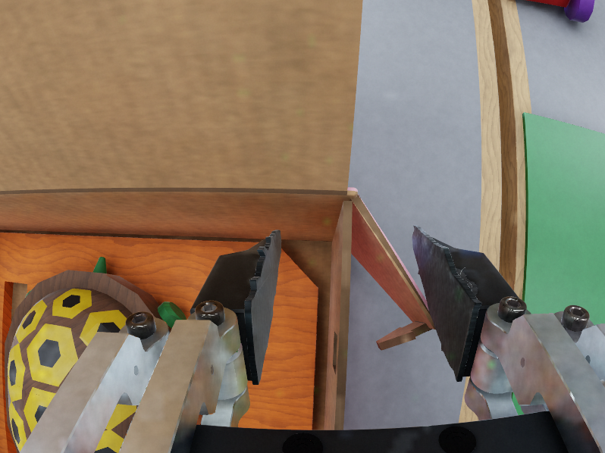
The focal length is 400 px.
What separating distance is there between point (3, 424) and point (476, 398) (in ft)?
0.831

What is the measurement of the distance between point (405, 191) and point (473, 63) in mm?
95

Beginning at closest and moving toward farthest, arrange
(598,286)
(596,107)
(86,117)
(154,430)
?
(154,430)
(86,117)
(598,286)
(596,107)

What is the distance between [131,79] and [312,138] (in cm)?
4.4

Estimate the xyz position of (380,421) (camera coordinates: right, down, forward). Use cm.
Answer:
(3.8, 9.5, 17.6)

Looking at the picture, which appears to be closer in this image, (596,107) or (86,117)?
(86,117)

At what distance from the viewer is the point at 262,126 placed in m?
0.090

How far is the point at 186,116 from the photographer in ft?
0.288

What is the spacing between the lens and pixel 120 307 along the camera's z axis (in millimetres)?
158

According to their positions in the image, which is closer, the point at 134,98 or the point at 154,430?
the point at 154,430

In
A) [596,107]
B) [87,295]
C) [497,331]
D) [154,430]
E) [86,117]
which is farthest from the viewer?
[596,107]

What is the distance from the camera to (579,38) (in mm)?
212

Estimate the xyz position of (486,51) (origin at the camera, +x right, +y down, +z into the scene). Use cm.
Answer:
(11.2, -10.8, 21.1)

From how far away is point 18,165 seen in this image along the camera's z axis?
4.06 inches

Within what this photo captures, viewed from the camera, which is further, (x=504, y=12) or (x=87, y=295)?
(x=504, y=12)

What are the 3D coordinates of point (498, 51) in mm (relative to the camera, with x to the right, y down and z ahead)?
(130, -118, 228)

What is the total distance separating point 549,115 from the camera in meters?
0.202

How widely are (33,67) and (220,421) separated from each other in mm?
88

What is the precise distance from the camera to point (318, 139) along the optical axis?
9.2cm

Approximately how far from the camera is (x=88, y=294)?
15.8cm

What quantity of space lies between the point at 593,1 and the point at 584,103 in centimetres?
7.3

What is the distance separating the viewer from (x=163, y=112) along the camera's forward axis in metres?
0.087

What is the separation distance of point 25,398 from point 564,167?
0.961ft
